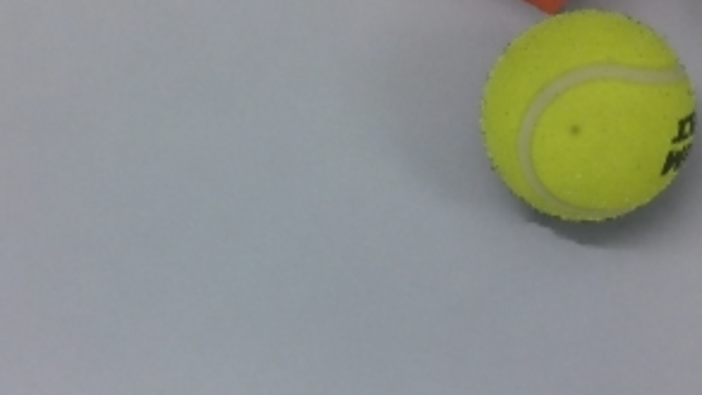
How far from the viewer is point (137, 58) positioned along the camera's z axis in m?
0.623

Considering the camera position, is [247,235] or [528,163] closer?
[528,163]

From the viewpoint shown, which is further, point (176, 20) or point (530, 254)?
point (176, 20)

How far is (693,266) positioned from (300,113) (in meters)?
0.142

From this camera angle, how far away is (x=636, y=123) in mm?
537

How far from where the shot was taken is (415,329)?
577mm

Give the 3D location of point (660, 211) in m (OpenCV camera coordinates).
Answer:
(0.102, 0.005, 0.590)

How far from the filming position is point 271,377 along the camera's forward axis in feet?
1.878

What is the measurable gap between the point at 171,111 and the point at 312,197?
61mm

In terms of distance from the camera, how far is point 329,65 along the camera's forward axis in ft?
2.029

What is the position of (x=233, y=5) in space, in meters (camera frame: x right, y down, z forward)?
(-0.042, -0.069, 0.630)

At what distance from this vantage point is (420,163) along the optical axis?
1.973 feet

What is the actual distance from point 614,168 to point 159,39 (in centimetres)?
17.8

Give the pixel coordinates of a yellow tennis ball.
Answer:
[566,99]

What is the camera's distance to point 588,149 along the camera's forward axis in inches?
21.17

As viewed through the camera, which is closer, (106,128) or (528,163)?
(528,163)

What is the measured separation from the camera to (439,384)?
0.569 meters

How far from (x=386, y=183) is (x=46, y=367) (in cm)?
13.0
